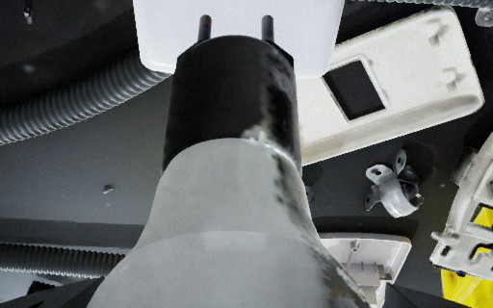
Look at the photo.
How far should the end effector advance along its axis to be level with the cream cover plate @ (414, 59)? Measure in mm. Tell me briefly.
Around 185 millimetres to go.
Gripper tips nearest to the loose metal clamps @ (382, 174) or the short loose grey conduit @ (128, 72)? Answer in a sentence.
It's the short loose grey conduit that's closer.
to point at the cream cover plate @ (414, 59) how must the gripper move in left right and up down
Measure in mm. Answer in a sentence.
84 millimetres to the right and 36 millimetres up should do it.
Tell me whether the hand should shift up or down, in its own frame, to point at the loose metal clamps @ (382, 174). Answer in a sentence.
In the tool frame, the vertical direction toward the loose metal clamps @ (382, 174) is down.
